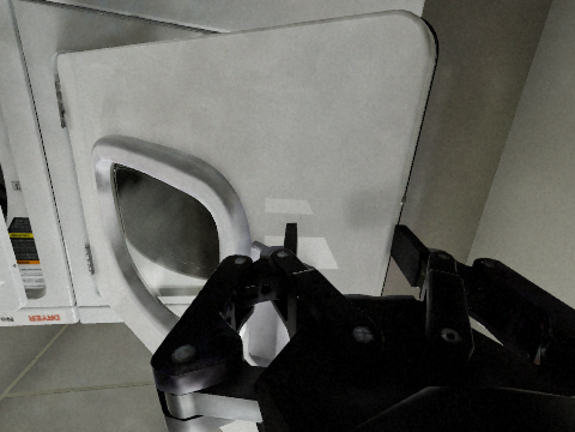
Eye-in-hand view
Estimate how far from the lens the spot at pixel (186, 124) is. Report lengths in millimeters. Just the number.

264

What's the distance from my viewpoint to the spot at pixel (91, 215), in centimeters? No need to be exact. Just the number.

52

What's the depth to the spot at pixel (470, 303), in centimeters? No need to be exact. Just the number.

12

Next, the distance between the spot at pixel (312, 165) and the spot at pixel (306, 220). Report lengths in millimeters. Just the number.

41

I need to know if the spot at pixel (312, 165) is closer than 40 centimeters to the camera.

Yes.

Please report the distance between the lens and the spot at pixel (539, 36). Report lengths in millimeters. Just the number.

734

